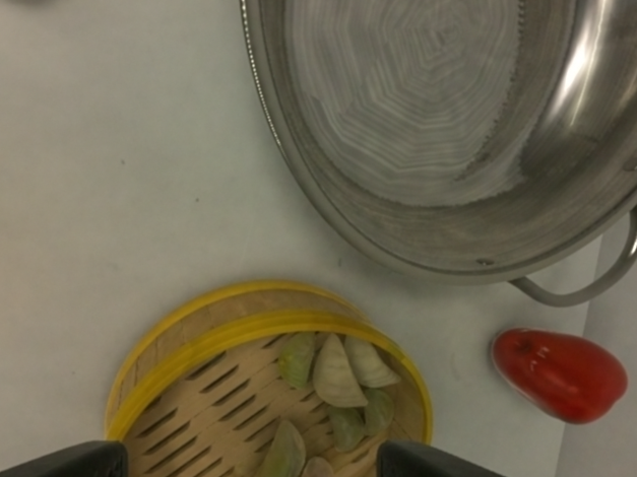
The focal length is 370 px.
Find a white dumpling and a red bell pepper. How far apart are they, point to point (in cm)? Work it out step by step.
White dumpling: pixel (335, 375), depth ≈ 24.1 cm
Red bell pepper: pixel (589, 388), depth ≈ 28.0 cm
Difference in the image plane ≈ 19.8 cm
Depth difference = 28.0 - 24.1 = 3.9 cm
Distance = √(difference in the image plane² + depth difference²) = √(19.8² + 3.9²) = 20.2 cm
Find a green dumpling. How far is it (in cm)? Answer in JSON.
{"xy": [291, 367], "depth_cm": 23.5}
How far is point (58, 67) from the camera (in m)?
0.19
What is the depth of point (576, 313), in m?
0.35
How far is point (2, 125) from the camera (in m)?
0.19
